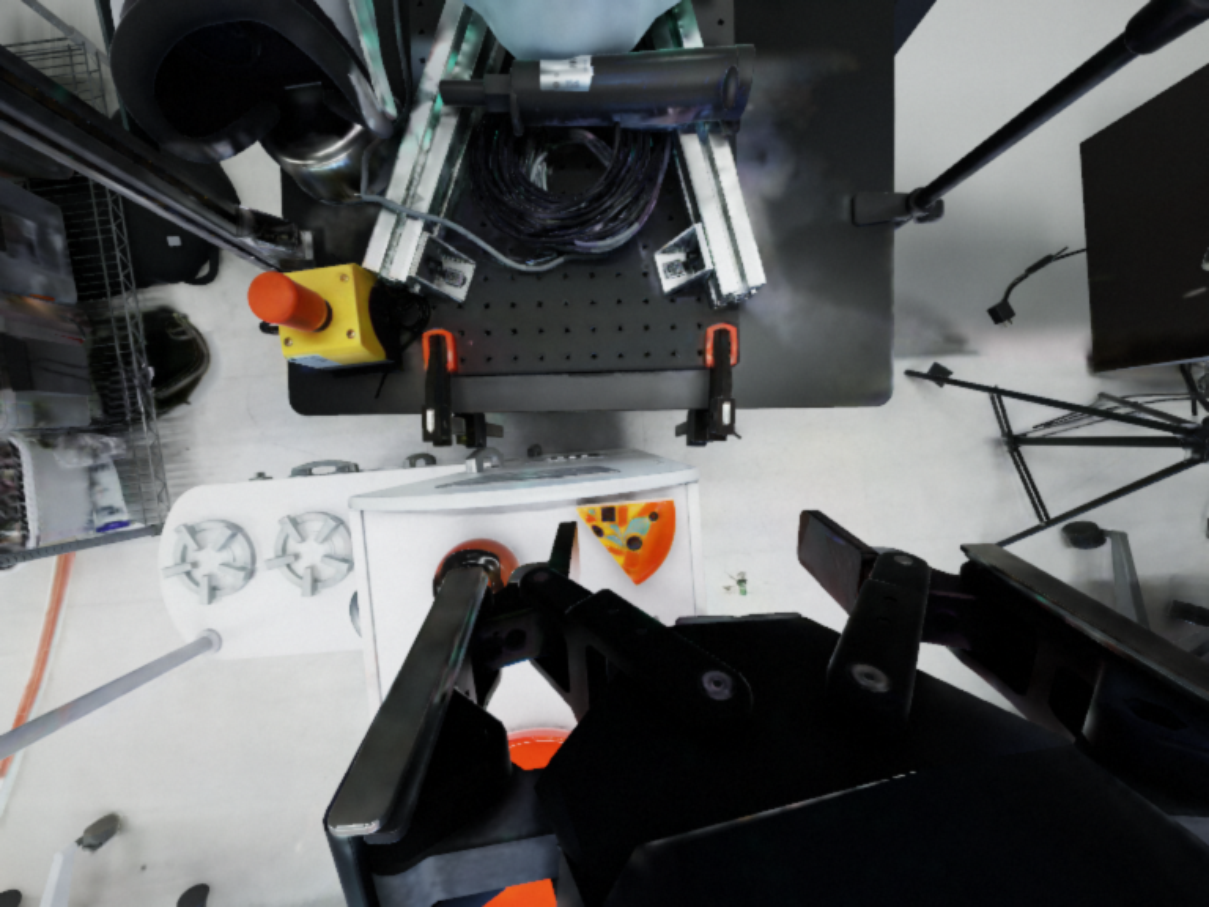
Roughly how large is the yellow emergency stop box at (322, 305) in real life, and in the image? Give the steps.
Actual size ≈ 9.7 cm
Edges: (319, 267), (329, 373)
Apparent size = √((329 - 319)² + (373 - 267)²) = 106 px
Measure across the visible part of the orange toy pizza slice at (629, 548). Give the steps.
Actual size ≈ 5.5 cm
Edges: (625, 500), (632, 580)
Apparent size = √((632 - 625)² + (580 - 500)²) = 80 px
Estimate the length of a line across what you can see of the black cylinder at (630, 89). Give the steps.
Actual size ≈ 24.4 cm
Edges: (439, 91), (750, 88)
Apparent size = √((750 - 439)² + (91 - 88)²) = 311 px
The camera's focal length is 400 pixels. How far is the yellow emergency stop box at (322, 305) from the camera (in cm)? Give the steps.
Depth = focal length · actual size / apparent size = 400 · 9.7 / 106 = 36.6 cm
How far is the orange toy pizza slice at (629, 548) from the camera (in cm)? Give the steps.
Depth = focal length · actual size / apparent size = 400 · 5.5 / 80 = 27.5 cm
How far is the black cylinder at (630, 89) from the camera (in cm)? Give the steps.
Depth = focal length · actual size / apparent size = 400 · 24.4 / 311 = 31.4 cm
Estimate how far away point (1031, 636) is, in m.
0.094
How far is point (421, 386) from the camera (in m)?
0.396
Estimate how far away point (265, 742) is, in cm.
114.1
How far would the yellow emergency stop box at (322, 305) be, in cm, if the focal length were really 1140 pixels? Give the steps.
Depth = focal length · actual size / apparent size = 1140 · 9.7 / 106 = 104.3 cm
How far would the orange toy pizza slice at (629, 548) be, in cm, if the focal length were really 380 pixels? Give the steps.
Depth = focal length · actual size / apparent size = 380 · 5.5 / 80 = 26.1 cm
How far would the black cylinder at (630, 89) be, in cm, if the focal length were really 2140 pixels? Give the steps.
Depth = focal length · actual size / apparent size = 2140 · 24.4 / 311 = 167.9 cm
